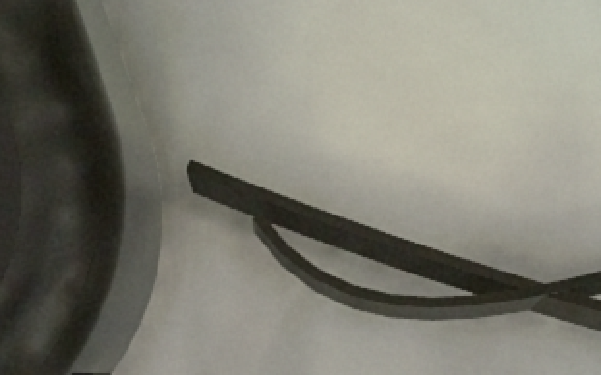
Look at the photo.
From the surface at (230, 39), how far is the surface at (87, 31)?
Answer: Looks like 3.4 centimetres.
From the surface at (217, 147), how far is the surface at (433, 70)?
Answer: Looks like 3.0 centimetres.
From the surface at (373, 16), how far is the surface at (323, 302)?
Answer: Looks like 3.8 centimetres.
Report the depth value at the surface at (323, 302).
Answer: 18.0 centimetres from the camera.
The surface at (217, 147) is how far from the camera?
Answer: Roughly 18.3 centimetres from the viewpoint.
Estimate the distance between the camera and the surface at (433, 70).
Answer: 18.3 centimetres from the camera.
